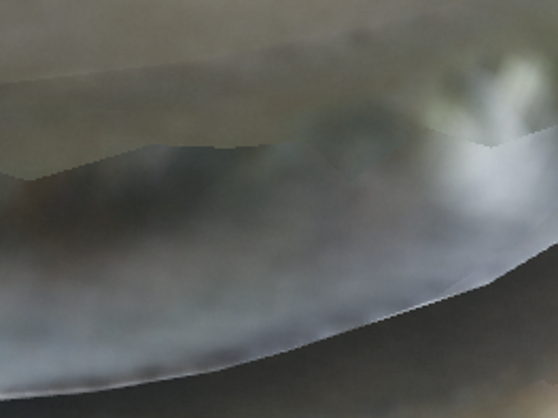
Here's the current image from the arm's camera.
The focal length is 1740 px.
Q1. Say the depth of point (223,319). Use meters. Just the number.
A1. 0.056

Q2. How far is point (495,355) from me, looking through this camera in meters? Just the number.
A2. 0.062

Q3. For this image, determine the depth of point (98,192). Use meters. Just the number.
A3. 0.054

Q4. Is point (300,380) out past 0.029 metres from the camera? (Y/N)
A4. Y

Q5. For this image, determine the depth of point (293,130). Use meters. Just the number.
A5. 0.055

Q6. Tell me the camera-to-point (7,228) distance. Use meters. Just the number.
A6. 0.054

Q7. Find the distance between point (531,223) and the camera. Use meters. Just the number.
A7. 0.060

